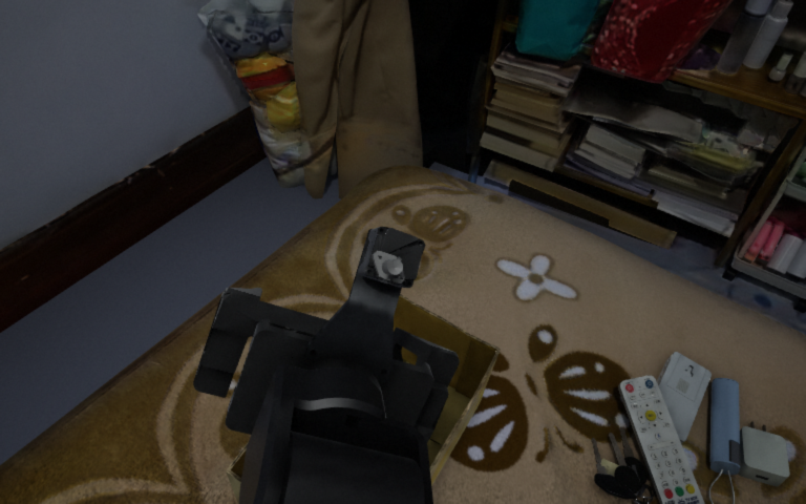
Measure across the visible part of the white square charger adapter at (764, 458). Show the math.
Actual size ≈ 5.7 cm
Opposite edges: (763, 482), (766, 430)
Size in the image = √((766 - 763)² + (482 - 430)²) = 52 px
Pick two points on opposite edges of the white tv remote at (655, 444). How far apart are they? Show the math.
Actual size ≈ 4.4 cm
Opposite edges: (641, 450), (677, 436)
Size in the image = √((677 - 641)² + (450 - 436)²) = 39 px
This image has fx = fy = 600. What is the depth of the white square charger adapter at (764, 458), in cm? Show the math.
Depth = focal length × actual size / size in the image = 600 × 5.7 / 52 = 65.8 cm
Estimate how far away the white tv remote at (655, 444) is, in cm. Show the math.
Depth = focal length × actual size / size in the image = 600 × 4.4 / 39 = 67.7 cm
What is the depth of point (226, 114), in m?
1.66
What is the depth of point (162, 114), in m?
1.48
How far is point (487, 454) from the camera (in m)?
0.66
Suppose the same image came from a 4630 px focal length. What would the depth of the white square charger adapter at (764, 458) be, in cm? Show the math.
Depth = focal length × actual size / size in the image = 4630 × 5.7 / 52 = 507.5 cm
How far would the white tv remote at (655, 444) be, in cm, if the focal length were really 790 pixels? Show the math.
Depth = focal length × actual size / size in the image = 790 × 4.4 / 39 = 89.1 cm
